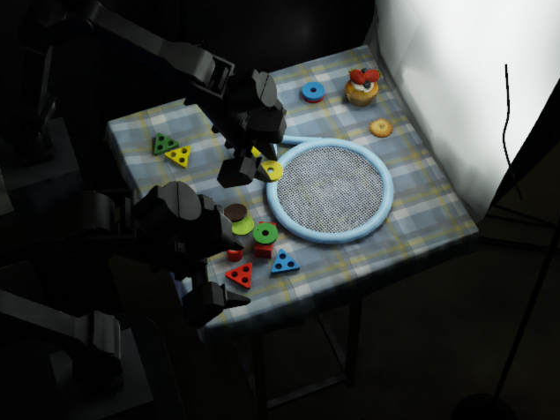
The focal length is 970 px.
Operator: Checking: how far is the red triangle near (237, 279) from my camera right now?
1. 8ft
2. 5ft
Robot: 2
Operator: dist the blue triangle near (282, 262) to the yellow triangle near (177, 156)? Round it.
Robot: 1ft.
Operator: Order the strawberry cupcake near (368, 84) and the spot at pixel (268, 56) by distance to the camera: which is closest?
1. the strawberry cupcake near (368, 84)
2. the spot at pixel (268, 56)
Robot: 1
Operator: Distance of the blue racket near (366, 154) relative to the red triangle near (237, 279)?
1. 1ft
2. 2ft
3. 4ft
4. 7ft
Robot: 1
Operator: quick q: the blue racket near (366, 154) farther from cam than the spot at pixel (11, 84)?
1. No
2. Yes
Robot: 1
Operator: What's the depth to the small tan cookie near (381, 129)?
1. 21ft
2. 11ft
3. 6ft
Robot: 3
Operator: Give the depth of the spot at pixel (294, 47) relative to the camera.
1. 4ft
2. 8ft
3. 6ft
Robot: 2
